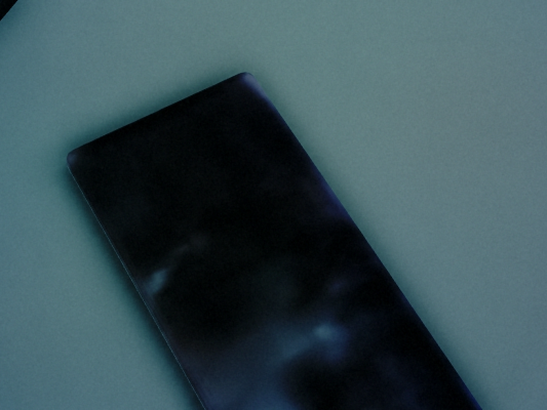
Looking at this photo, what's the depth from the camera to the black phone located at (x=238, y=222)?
Approx. 39 cm
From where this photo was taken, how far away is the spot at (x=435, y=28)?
Approx. 44 cm
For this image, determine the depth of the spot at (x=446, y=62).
Approx. 44 cm
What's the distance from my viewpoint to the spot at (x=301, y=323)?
Approx. 37 cm
